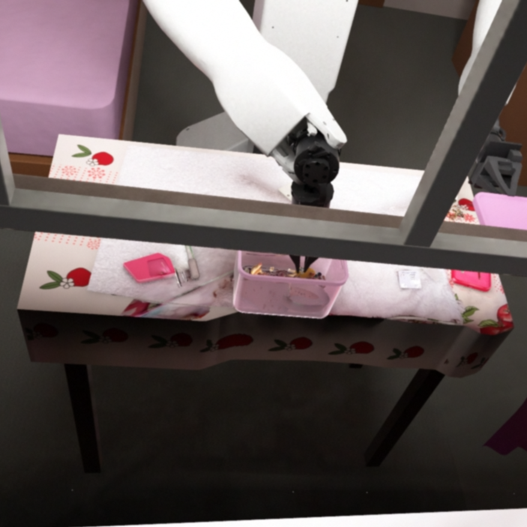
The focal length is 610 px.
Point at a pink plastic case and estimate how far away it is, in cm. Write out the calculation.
Pixel: (161, 263)
Endpoints: (130, 274), (171, 262)
Size in the image = √((171 − 130)² + (274 − 262)²) = 43 px
Actual size ≈ 7.0 cm
Depth = focal length × actual size / size in the image = 610 × 7.0 / 43 = 99.3 cm
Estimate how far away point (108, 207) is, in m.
0.665
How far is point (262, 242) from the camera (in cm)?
70.6
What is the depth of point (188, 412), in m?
1.653
